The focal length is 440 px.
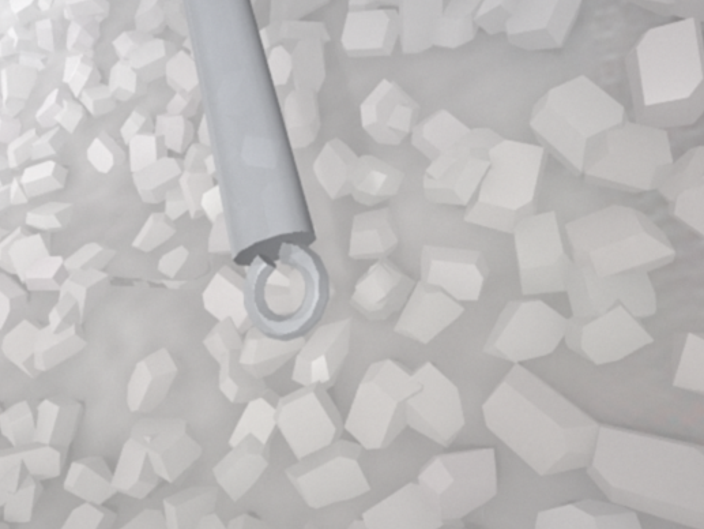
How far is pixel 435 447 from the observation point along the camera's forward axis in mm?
72

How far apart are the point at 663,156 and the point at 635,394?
36 millimetres

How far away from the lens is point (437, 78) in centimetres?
9.2

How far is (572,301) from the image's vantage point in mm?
75

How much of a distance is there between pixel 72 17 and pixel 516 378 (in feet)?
0.543

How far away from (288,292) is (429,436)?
0.040 meters

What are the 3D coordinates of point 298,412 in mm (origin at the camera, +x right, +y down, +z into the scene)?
(-10, 27, 79)

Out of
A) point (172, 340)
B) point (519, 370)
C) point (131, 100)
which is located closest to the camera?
point (519, 370)

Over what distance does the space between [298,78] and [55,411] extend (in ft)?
0.312

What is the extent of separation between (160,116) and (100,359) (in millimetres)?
72

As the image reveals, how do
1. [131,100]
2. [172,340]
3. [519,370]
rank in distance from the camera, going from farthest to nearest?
[131,100] > [172,340] > [519,370]

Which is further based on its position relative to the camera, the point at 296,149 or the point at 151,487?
the point at 296,149

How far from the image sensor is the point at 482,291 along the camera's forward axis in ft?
0.275

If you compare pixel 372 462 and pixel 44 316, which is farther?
pixel 44 316

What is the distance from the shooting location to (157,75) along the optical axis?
0.130 metres

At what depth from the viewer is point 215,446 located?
89 mm

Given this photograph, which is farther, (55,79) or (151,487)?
(55,79)

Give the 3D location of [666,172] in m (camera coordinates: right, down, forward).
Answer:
(0.048, -0.014, 0.071)

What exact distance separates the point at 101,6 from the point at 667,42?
15.3 cm

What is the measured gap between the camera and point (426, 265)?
8.7 cm

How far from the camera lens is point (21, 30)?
14.5cm

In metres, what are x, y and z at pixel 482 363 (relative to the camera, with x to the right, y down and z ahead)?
(0.022, 0.017, 0.076)

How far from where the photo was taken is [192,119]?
0.129 meters
